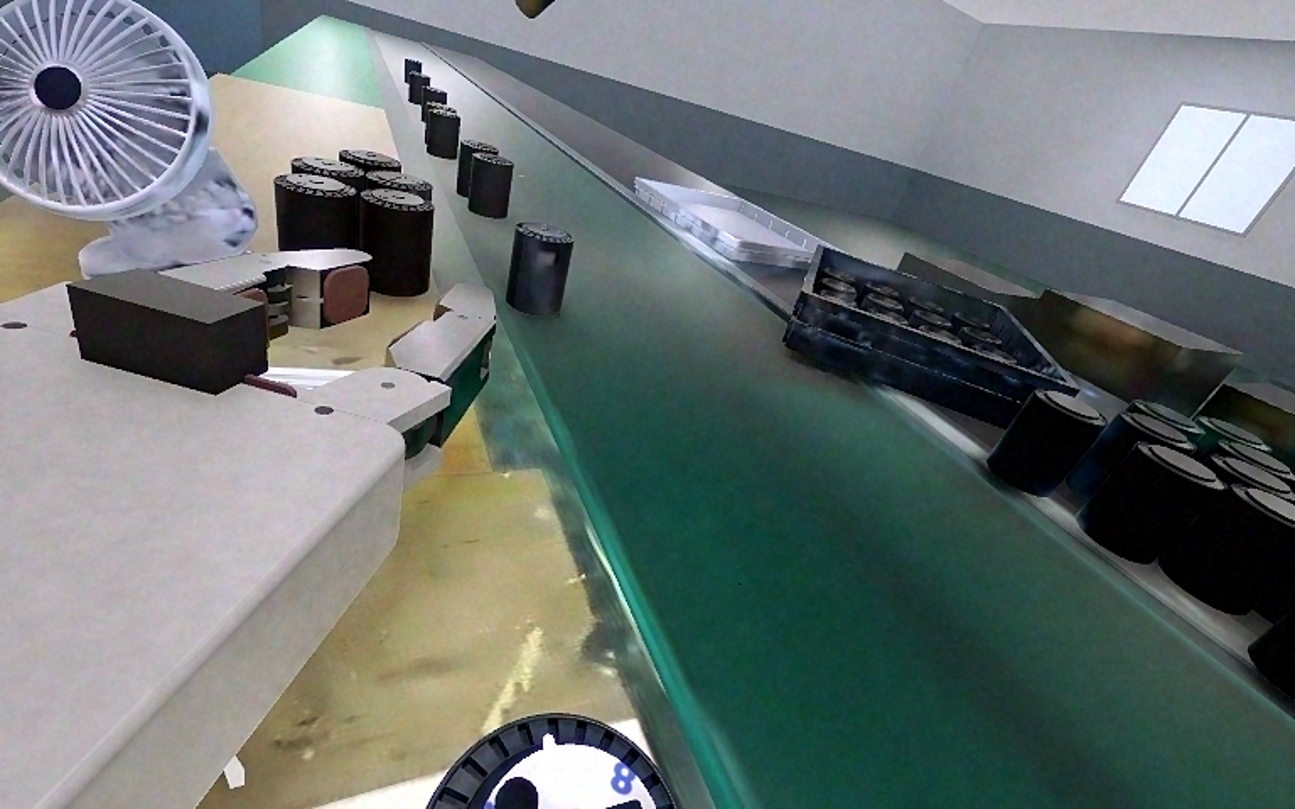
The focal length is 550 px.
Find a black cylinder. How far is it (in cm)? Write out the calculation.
Location: (1145, 508)
Endpoints: (1110, 550), (1189, 457)
Size in pixels = sqrt((1189 - 1110)^2 + (550 - 457)^2) = 122 px
True size: about 9.5 cm
Depth = focal length * true size / size in pixels = 550 * 9.5 / 122 = 42.8 cm
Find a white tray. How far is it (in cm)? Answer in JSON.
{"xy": [742, 218], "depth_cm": 136.3}
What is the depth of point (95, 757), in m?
0.082
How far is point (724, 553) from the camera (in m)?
0.352
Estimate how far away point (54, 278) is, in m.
0.398
